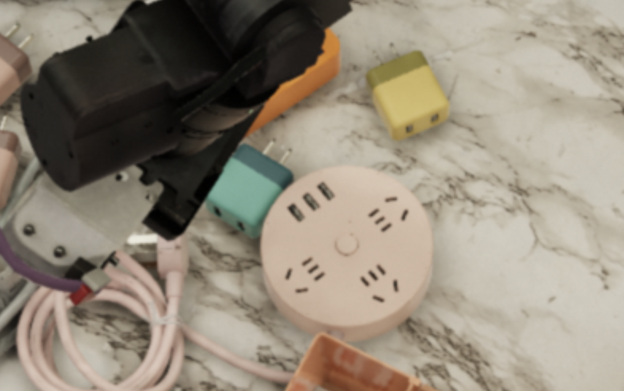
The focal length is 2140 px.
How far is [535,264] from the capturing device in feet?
4.49

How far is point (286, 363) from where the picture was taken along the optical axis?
1.35 meters

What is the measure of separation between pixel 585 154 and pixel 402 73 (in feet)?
0.43

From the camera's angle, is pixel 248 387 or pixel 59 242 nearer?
pixel 59 242

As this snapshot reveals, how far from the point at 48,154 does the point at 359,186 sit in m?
0.34

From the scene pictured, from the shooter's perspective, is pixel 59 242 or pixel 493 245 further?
pixel 493 245

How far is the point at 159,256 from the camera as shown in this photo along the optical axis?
4.402ft

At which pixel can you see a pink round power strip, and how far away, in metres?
(345, 243), 1.344 metres

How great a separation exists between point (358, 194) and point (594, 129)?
6.68 inches

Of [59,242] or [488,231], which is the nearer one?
[59,242]

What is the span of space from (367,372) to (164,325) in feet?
0.47

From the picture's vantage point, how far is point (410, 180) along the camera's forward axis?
1.40m

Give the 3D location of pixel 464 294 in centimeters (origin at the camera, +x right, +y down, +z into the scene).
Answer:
(9.7, 6.3, 136.3)

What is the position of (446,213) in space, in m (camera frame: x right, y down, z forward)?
(0.087, 0.012, 1.385)

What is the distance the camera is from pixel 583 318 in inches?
53.32

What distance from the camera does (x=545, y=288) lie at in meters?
1.36

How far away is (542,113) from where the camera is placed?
1.41 m

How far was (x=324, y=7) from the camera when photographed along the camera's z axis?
1.03 metres
